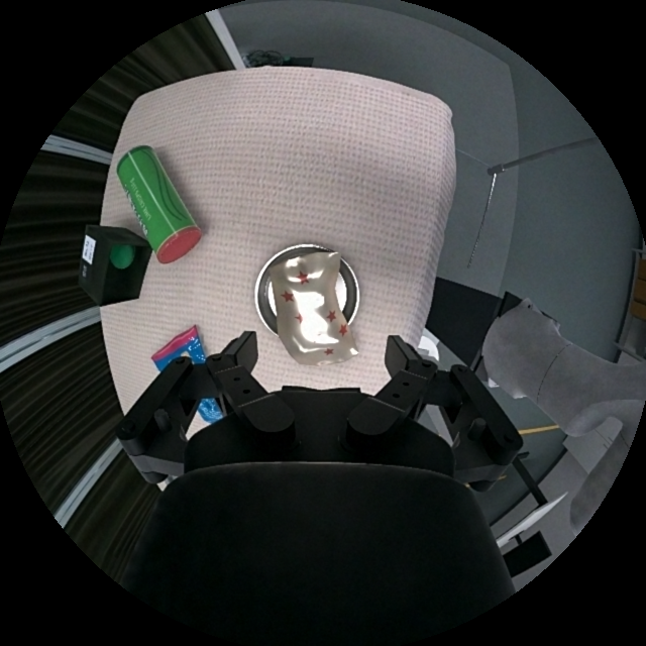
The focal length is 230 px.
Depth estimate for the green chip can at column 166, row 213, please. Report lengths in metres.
0.218 m.

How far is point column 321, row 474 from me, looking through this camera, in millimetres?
24 mm.

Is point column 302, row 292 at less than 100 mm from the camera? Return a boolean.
False

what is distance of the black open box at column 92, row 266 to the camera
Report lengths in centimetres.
21.2 cm.

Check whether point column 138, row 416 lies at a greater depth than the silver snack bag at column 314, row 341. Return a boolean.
False

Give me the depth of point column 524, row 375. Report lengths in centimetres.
24.0 cm.

